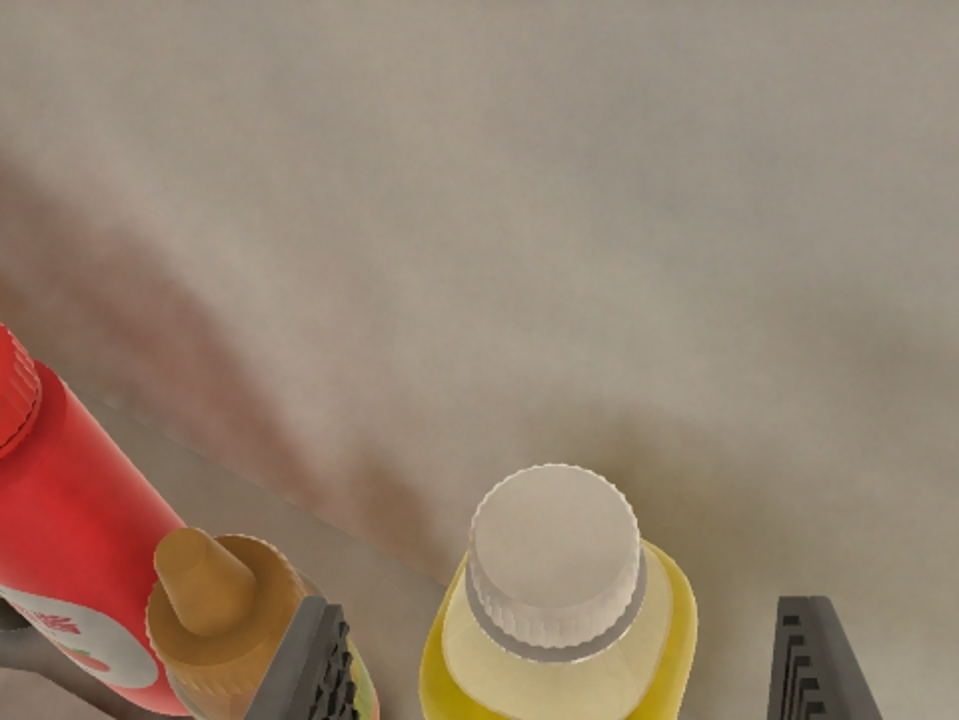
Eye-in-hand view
| left or right from the fingertips to pixel <636, 271> | Right |
| left/right shift for pixel <490, 249> | 0.017 m left |
| fingers to pixel <636, 271> forward along the gripper's pointing direction | 0.063 m |
